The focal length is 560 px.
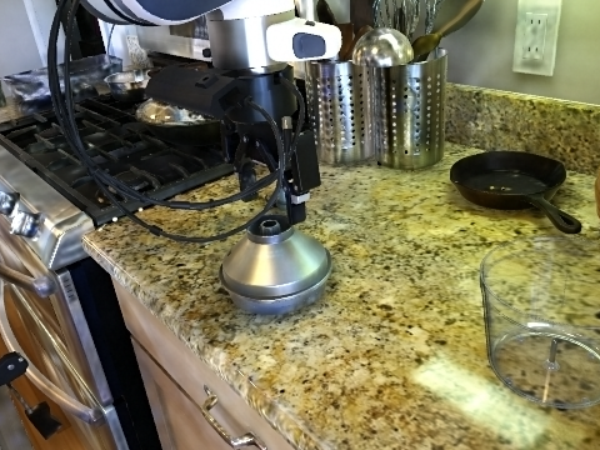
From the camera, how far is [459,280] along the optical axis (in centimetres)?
67.4

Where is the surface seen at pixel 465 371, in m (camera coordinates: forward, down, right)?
(0.544, 0.139, 0.157)

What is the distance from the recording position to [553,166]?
862 mm

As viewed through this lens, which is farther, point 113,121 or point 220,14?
point 113,121

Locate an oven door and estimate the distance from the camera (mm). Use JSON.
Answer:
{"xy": [58, 310], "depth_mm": 990}

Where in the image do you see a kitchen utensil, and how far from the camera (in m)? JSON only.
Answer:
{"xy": [419, 46], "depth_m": 0.856}

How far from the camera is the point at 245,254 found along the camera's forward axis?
25.46 inches

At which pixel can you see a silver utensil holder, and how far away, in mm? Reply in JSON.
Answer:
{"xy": [435, 83], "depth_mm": 896}

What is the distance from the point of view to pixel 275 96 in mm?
559

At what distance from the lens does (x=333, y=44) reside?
0.530m

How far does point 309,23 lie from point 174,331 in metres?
0.379

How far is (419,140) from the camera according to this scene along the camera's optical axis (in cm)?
93.1

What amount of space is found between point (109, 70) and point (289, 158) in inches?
59.19

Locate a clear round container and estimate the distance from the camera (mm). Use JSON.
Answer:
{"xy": [568, 299], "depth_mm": 559}

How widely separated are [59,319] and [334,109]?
0.628 meters

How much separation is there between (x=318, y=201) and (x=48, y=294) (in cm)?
45.8

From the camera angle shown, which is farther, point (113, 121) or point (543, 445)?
point (113, 121)

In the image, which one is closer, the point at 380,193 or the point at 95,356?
the point at 380,193

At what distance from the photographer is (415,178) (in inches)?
36.77

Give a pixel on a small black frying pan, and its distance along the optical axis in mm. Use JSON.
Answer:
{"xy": [526, 180], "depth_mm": 877}

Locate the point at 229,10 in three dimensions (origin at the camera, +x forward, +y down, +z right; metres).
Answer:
(0.514, -0.197, -0.065)

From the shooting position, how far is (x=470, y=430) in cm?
48.4
